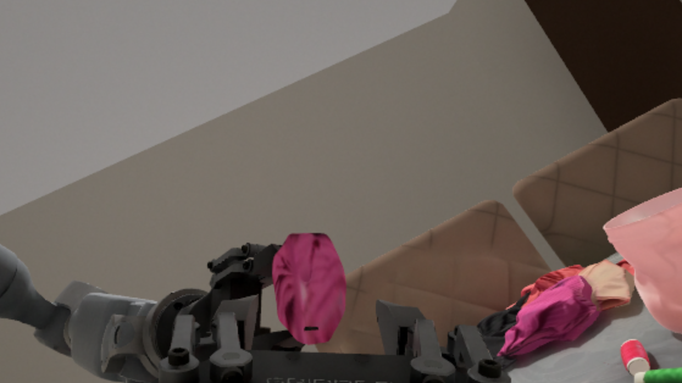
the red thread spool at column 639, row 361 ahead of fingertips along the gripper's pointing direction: 176 millimetres
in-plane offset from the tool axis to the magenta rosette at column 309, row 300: left by 3 millimetres / down by 4 millimetres
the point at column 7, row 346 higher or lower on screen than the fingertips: lower
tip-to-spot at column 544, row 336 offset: right by 276 millimetres / down by 136 millimetres / forward by 307 millimetres
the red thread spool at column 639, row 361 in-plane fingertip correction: right by 290 millimetres / down by 108 millimetres
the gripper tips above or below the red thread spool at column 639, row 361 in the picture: above
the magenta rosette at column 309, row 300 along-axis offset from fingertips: 10 millimetres
